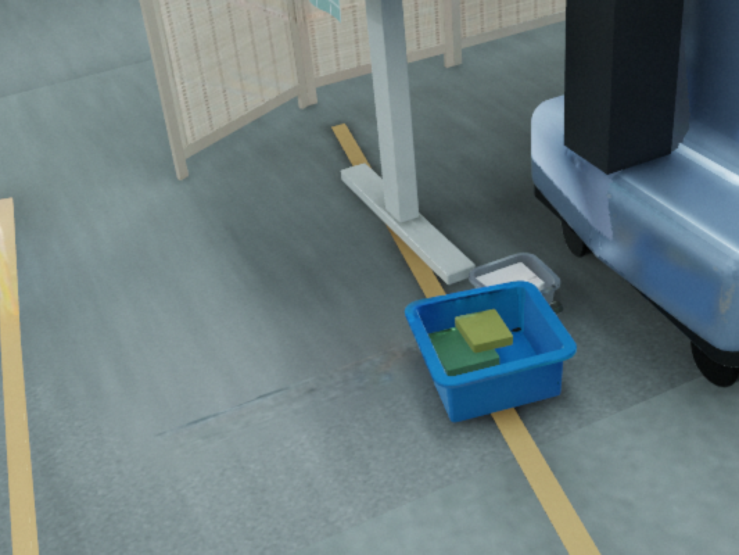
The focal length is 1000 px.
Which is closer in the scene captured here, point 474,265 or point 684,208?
point 684,208

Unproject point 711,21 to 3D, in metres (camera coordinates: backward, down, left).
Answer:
(-1.706, -0.437, -0.585)

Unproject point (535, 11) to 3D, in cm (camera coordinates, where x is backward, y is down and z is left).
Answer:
(-313.3, -83.2, -52.1)

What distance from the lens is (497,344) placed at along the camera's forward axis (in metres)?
1.84

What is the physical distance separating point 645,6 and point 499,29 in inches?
58.92

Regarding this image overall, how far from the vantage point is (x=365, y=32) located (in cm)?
291.8

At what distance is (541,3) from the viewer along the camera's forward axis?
123.12 inches

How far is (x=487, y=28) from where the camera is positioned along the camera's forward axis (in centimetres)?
308.6

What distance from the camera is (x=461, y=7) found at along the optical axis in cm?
301.0

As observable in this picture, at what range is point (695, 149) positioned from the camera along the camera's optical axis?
181.5 centimetres

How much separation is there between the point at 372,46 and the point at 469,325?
65.1cm

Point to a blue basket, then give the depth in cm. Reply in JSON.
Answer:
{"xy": [481, 394], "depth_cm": 175.8}

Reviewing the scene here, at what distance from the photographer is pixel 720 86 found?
5.701ft

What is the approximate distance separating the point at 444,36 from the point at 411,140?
94.7 centimetres

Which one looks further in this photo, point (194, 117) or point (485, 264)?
point (194, 117)

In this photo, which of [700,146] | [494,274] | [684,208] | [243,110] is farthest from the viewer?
[243,110]

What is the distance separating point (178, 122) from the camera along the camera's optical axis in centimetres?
257.6

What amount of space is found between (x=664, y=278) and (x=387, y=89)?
0.73 metres

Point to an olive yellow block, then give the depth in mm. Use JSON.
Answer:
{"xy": [490, 329], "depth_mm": 1864}
